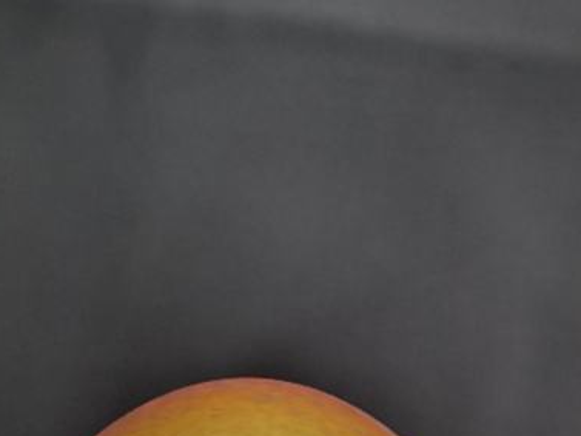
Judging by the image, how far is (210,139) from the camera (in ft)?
0.45

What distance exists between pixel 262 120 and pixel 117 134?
2.9 centimetres

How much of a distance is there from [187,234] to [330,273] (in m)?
0.03

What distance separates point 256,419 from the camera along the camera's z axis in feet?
0.27

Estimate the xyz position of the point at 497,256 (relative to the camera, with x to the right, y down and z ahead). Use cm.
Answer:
(4.1, 0.8, 13.8)

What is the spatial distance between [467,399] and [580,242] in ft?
0.13

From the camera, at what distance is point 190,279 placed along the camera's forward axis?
0.13 meters

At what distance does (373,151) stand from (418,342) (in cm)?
3.9

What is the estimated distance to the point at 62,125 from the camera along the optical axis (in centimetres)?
13.6

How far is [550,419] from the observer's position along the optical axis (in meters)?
0.14

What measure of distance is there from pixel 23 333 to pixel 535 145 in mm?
108

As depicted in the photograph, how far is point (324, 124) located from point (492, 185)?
0.04 metres

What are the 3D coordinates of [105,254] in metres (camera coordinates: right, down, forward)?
(-0.037, 0.007, 0.133)

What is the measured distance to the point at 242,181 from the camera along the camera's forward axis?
5.38 inches

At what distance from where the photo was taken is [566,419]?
135mm

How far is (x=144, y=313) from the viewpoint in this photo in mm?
132

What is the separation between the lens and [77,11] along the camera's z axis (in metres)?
0.14

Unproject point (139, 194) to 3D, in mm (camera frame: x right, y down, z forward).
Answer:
(-30, -5, 135)
